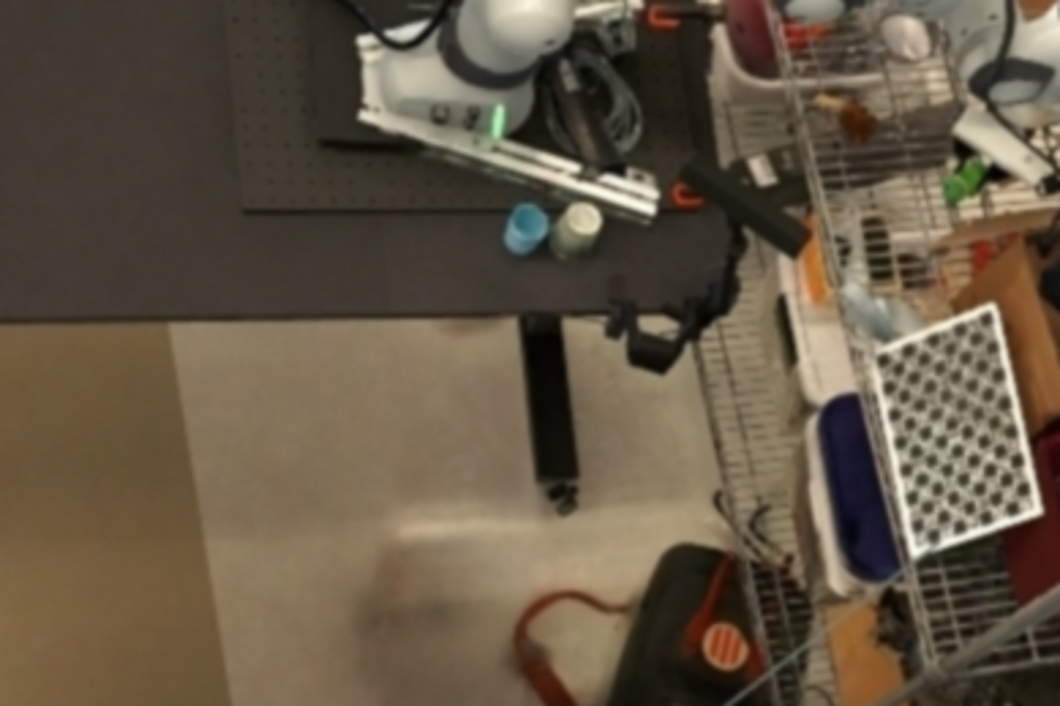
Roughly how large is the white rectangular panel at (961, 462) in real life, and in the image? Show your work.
Real span ≈ 29.6 cm
Edge pixels: (932, 327), (978, 536)
Span in pixels = √((978 - 932)² + (536 - 327)²) = 214 px
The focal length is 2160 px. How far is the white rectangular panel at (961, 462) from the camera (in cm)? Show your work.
Distance from the camera = focal length × real span / span in pixels = 2160 × 29.6 / 214 = 298.8 cm
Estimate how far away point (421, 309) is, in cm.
277.2
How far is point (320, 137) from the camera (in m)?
2.751
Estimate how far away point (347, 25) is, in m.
2.806
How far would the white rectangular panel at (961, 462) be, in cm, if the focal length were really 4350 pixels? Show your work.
Distance from the camera = focal length × real span / span in pixels = 4350 × 29.6 / 214 = 601.7 cm
